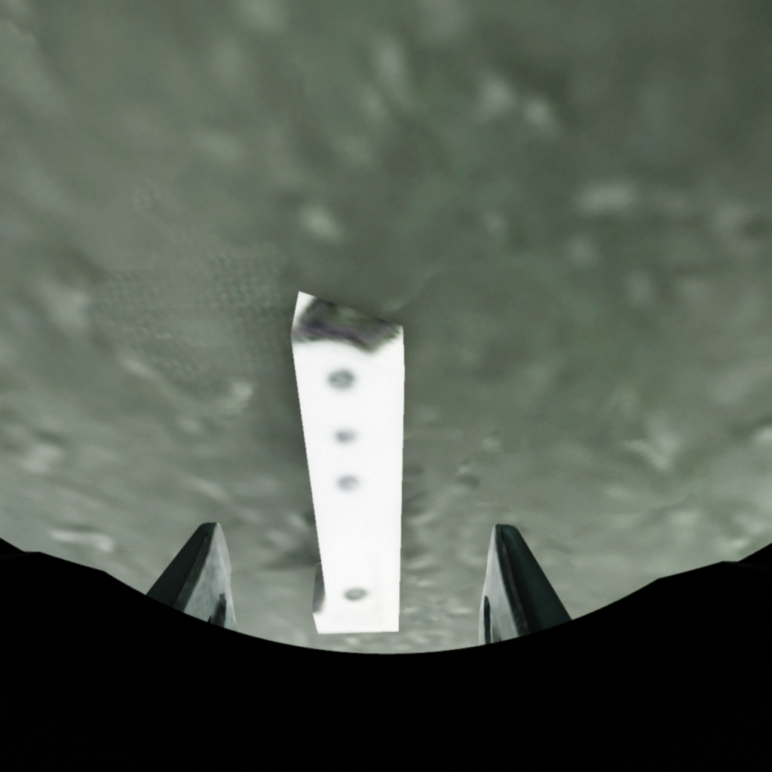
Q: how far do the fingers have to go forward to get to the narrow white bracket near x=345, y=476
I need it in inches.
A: 0.3
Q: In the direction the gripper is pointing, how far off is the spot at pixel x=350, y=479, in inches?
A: 0.3
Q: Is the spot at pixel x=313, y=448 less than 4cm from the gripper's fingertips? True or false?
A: True
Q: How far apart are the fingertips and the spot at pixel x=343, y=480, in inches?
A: 0.5
